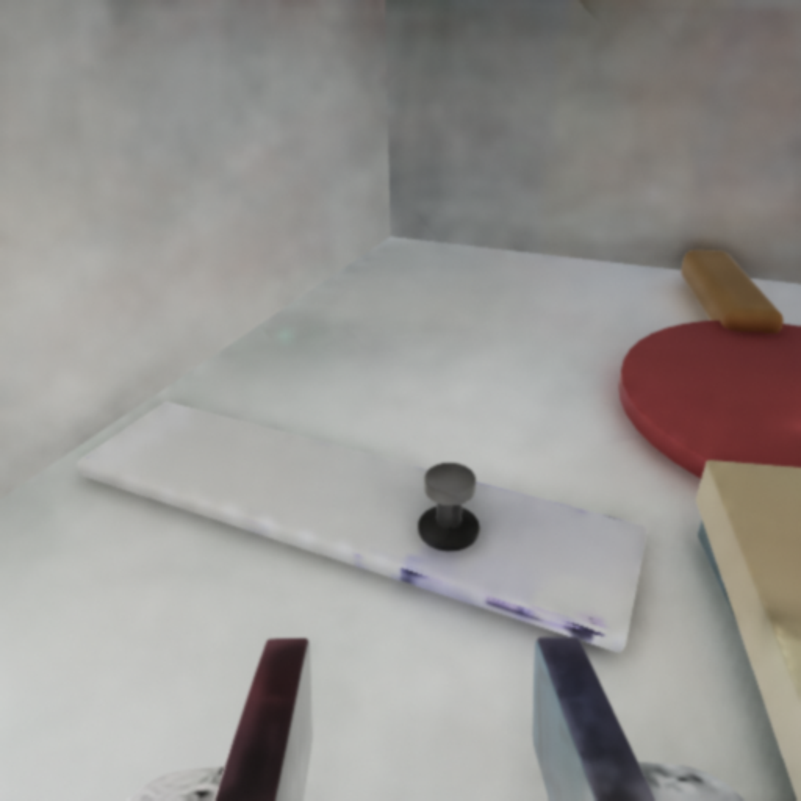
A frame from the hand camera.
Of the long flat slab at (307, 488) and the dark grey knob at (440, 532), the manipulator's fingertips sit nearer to the dark grey knob.
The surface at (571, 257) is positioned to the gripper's right.
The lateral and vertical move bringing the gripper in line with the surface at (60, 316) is 13.5 centimetres left and 5.0 centimetres up.
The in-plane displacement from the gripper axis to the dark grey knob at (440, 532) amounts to 0.9 centimetres right and 1.2 centimetres down.
